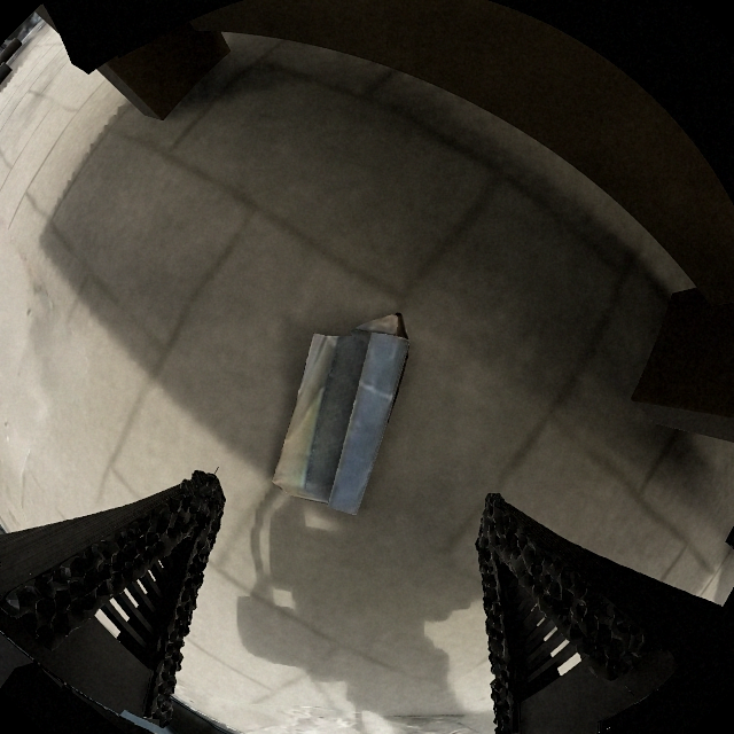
Question: Which one is less deep in the scene, pixel (483,549) or pixel (551,414)?
Answer: pixel (483,549)

Question: What's the range from the camera to pixel (507,299) (inches)? Number only.
Answer: 7.1

Question: How far away does pixel (481,209) sit from the point where this was shot (inches)? Number only.
Answer: 7.1

Question: Compute the depth of pixel (457,494) in camera coordinates. Report lengths in inches. Number only.
Answer: 7.2

Question: distance camera pixel (196,272)
Report lengths in inches. Number only.
Answer: 7.5

Question: depth of pixel (526,482)
Report lengths in inches. Number only.
Answer: 7.1

